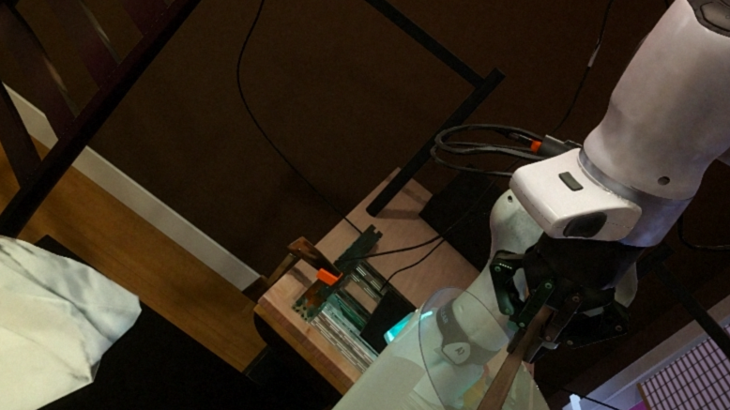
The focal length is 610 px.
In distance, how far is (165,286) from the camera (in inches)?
77.63

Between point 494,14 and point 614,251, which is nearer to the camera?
point 614,251

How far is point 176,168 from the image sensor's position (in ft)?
6.791

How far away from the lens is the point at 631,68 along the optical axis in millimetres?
440

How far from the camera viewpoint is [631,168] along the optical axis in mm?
445

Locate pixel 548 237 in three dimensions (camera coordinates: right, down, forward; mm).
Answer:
(155, 28, 523)

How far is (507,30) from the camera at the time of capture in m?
1.772

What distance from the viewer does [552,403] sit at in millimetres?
2230

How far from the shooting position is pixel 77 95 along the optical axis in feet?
6.573

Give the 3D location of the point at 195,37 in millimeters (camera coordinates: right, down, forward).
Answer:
(-530, -525, 1880)

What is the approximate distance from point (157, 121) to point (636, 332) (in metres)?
1.778

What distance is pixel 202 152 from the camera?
2.035m

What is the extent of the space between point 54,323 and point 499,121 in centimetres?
147.7

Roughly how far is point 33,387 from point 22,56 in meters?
0.772

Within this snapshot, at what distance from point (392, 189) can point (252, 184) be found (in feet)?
2.322

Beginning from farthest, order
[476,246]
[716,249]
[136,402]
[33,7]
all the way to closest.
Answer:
[33,7]
[476,246]
[136,402]
[716,249]

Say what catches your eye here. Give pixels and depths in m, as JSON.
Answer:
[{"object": "white cloth", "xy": [12, 312], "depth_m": 0.657}]

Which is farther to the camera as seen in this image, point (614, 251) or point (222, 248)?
point (222, 248)
